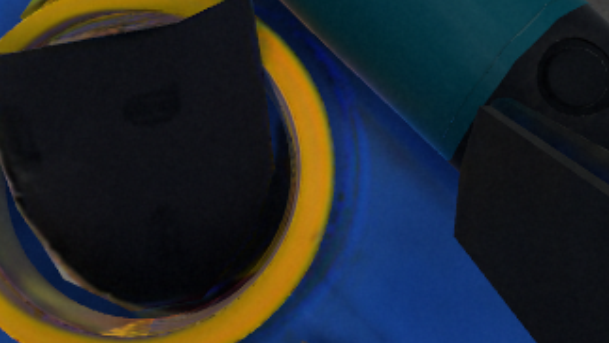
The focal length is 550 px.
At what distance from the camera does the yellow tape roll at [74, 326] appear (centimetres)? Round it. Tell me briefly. About 13 cm.
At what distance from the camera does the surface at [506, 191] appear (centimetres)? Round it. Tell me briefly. About 9 cm.
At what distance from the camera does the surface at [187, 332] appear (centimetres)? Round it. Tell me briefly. About 14 cm.
